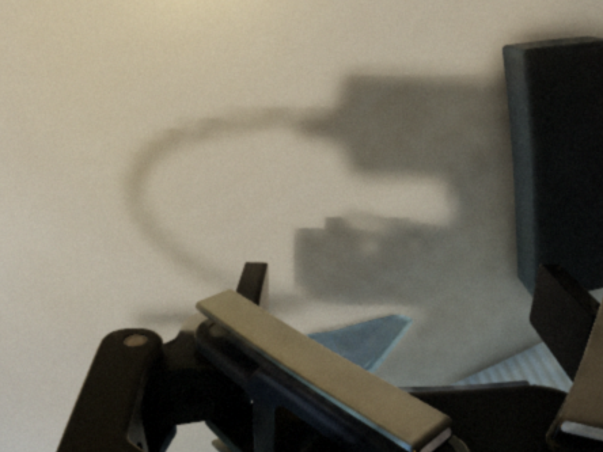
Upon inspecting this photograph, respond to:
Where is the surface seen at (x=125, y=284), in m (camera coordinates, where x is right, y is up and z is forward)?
(-0.096, -0.032, 0.274)

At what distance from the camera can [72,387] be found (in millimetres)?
306

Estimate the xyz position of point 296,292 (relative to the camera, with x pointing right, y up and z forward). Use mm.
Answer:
(-3, -35, 274)

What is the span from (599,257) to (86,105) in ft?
0.86

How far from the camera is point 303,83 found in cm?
23.2

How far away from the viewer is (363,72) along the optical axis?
229 mm

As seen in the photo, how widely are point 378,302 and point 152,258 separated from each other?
0.398ft

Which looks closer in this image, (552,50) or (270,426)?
(270,426)

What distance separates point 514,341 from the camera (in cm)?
28.5

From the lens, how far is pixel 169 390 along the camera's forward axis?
0.11m

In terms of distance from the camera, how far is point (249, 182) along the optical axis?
251 mm

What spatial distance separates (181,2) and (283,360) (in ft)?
0.61

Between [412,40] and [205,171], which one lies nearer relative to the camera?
[412,40]

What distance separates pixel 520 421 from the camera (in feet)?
0.28

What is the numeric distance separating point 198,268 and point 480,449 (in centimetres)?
20.9

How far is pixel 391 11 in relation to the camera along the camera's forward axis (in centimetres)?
21.8

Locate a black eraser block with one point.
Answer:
(557, 219)
